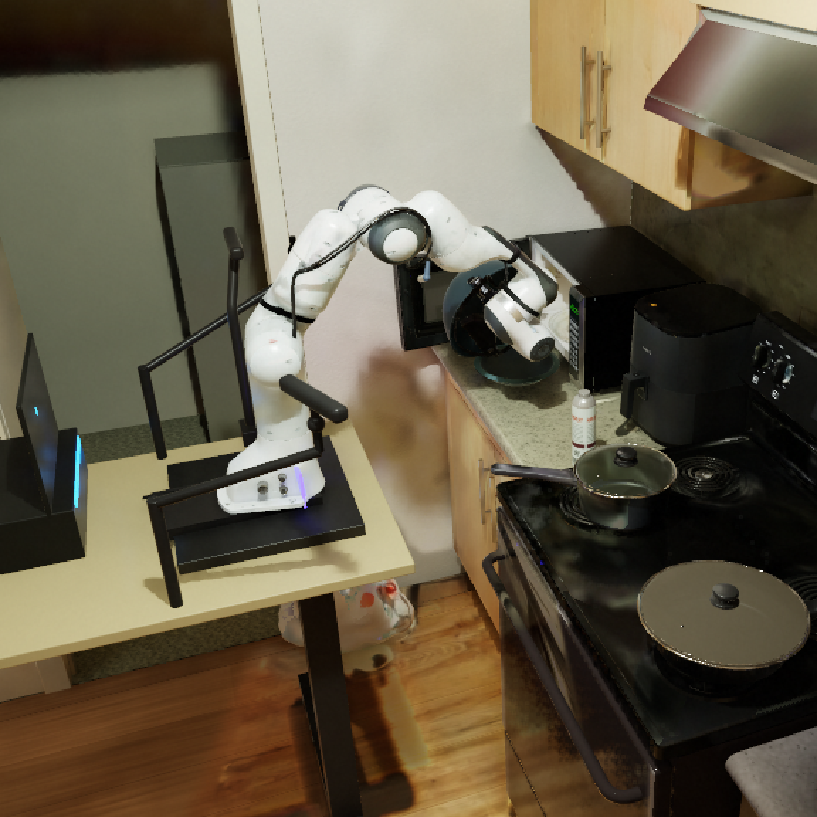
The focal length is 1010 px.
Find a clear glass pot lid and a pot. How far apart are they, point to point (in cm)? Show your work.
Clear glass pot lid: pixel (620, 471), depth ≈ 190.8 cm
Pot: pixel (616, 511), depth ≈ 188.9 cm
Difference in the image plane ≈ 7.4 cm
Depth difference = 190.8 − 188.9 = 1.9 cm
Total distance = √(difference in the image plane² + depth difference²) = √(7.4² + 1.9²) = 7.6 cm
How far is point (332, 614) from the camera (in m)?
2.109
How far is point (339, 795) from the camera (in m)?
2.344
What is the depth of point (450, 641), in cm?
309.6
